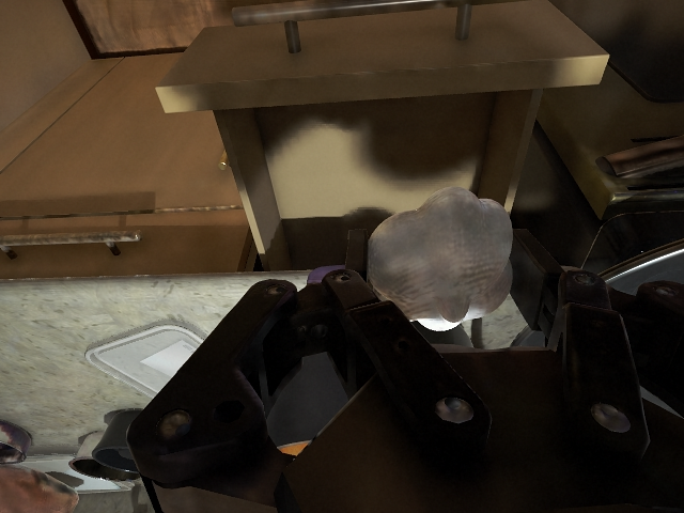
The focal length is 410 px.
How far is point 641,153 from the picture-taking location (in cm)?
30.3

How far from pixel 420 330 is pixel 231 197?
0.309m

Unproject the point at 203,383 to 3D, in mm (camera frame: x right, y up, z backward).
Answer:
(-28, -25, -82)

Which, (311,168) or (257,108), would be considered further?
(311,168)

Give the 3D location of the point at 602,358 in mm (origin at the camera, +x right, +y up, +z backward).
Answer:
(51, -20, -80)

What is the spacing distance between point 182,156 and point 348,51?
1.303ft

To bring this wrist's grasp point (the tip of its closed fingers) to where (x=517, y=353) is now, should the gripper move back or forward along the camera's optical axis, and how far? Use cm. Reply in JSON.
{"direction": "back", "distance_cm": 7.4}

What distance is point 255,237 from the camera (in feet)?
1.336

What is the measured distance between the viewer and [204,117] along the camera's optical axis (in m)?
0.697

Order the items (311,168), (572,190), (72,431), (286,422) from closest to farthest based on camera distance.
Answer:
(286,422) < (572,190) < (311,168) < (72,431)

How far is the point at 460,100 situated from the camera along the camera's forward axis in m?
0.386

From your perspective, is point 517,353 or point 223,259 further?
point 223,259

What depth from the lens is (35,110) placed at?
773mm

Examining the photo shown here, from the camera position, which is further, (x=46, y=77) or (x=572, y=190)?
(x=46, y=77)

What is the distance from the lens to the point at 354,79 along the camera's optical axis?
0.272 m

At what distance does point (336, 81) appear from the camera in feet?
0.896

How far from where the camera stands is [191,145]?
631mm

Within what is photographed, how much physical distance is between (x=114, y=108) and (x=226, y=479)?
84.5cm

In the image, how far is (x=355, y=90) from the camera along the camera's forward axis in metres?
0.277

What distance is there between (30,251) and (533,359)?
57.4cm

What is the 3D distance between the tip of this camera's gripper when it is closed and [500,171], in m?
0.247

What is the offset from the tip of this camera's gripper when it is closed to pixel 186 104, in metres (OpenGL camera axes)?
(-0.145, 0.103, -0.121)

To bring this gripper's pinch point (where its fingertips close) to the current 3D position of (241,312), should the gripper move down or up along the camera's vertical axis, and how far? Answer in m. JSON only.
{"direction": "down", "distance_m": 0.018}

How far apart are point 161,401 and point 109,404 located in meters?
0.588

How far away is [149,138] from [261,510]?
0.700 m

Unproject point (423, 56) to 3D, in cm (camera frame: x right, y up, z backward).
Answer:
(5.5, 13.6, -27.9)

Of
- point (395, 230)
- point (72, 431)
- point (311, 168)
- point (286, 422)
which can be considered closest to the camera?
point (395, 230)
